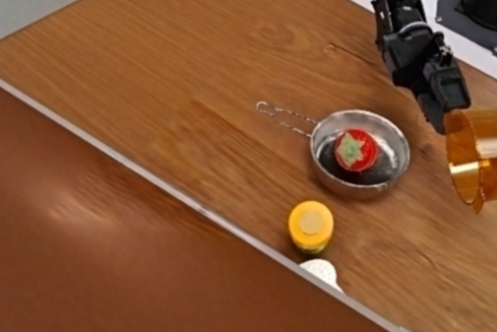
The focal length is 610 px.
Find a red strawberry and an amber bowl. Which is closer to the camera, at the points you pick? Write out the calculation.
Red strawberry: pixel (361, 153), depth ≈ 57.1 cm
Amber bowl: pixel (482, 162), depth ≈ 48.7 cm
Comparison: 48.7 < 57.1
Answer: amber bowl
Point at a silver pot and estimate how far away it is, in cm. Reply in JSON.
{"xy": [394, 145], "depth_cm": 61.5}
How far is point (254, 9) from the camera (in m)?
0.754
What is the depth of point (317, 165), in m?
0.575
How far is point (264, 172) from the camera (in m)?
0.584
